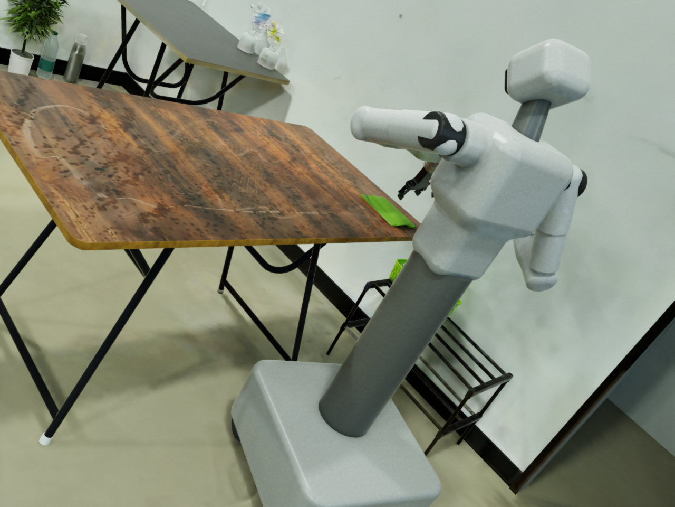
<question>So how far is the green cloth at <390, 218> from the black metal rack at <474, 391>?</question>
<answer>approx. 0.64 m</answer>
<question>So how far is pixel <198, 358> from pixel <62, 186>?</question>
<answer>approx. 1.03 m</answer>
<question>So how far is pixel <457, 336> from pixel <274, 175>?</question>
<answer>approx. 1.09 m</answer>
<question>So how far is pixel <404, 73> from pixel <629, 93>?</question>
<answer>approx. 0.90 m</answer>
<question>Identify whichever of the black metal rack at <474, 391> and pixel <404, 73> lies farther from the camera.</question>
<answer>pixel <404, 73></answer>
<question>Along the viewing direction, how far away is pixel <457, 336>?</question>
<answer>approx. 2.47 m</answer>
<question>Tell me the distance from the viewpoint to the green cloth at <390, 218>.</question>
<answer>approx. 1.96 m</answer>
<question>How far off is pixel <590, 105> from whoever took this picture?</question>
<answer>approx. 2.11 m</answer>
